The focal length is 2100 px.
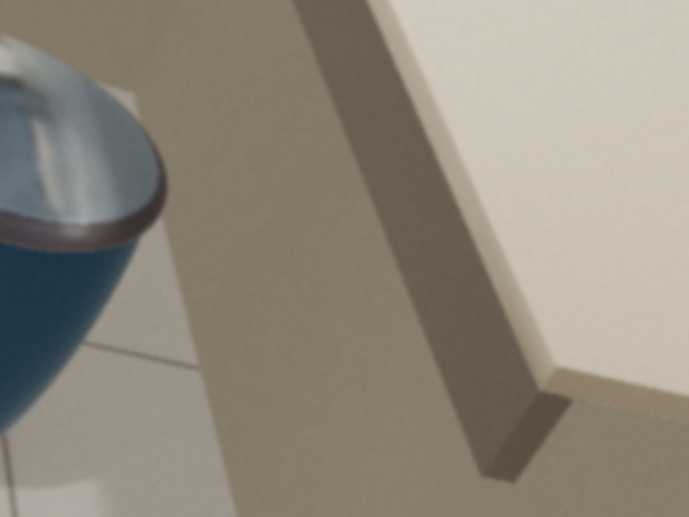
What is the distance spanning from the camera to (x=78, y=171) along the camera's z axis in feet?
6.549

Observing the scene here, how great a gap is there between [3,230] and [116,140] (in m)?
0.212

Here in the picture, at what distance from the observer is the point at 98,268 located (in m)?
2.015

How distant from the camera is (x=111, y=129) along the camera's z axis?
2.090 meters

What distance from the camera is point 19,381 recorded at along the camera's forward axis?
81.28 inches

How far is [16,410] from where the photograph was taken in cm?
211.5

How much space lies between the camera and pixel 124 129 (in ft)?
6.928

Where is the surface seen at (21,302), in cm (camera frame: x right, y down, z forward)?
(-29.6, 4.0, 197.8)

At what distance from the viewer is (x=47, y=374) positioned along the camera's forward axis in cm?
209.7

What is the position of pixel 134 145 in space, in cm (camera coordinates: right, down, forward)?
(-20.6, -11.2, 209.9)

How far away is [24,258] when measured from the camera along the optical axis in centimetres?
194.6

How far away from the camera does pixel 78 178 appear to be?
78.28 inches

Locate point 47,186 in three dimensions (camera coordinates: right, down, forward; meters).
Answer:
(-0.271, -0.067, 1.957)
